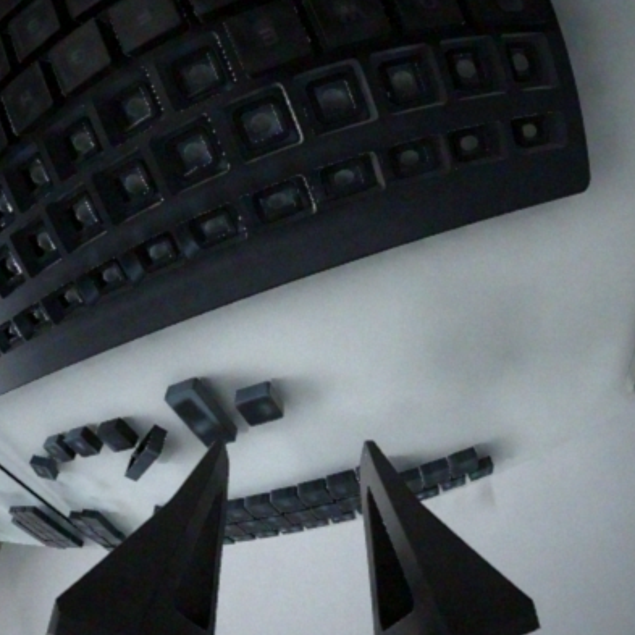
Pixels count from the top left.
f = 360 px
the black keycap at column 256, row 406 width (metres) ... 0.018
